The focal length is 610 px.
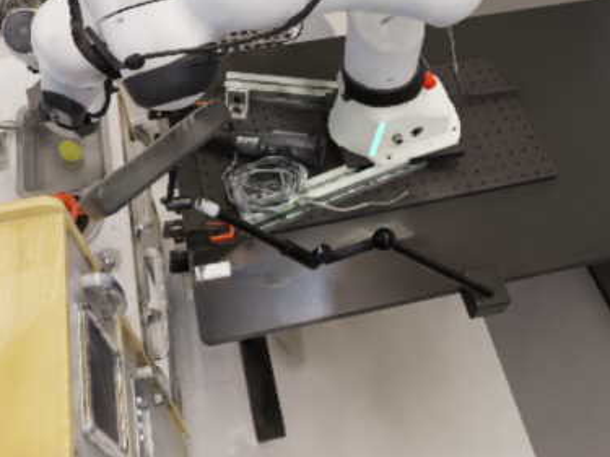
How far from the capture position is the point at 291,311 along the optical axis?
91.5cm

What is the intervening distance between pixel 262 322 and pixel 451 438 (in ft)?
2.776

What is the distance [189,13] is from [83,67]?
0.149 meters

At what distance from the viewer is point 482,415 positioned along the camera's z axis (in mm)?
1563

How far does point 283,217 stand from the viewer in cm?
97.2

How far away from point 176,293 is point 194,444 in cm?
41.2

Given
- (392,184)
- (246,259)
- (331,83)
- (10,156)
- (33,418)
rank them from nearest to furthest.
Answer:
(33,418) → (246,259) → (392,184) → (331,83) → (10,156)

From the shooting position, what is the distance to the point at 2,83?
1.340m

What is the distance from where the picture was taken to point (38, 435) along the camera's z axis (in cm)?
53.1

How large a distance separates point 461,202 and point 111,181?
2.197 ft

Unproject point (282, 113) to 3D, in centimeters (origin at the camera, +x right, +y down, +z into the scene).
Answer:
(-4.2, -21.2, 110.9)

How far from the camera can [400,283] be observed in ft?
3.103

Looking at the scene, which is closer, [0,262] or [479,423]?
[0,262]

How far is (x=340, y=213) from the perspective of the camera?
99.6 centimetres

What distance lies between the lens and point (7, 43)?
0.920 meters

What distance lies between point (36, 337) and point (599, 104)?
106.0cm

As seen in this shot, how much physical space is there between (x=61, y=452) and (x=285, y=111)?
734 mm

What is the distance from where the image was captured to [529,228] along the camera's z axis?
100.7 centimetres

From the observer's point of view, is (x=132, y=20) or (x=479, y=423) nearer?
(x=132, y=20)

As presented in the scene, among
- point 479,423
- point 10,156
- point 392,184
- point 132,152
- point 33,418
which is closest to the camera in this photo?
point 33,418

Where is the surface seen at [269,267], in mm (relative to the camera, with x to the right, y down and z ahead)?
(-56, 60, 953)

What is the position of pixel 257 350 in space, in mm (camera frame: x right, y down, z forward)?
(-122, 314, 1589)
